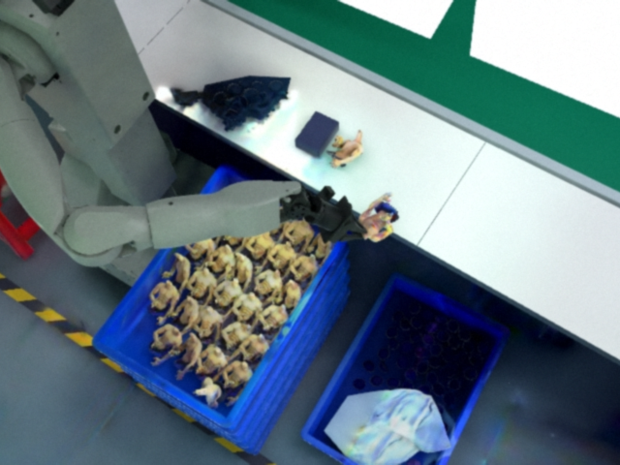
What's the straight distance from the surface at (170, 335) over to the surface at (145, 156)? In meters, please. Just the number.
0.54

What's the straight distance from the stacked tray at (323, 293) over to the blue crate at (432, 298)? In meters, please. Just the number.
0.53

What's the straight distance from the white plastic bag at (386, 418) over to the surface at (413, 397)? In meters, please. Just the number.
0.11

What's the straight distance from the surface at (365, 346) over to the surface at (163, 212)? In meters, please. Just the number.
1.18

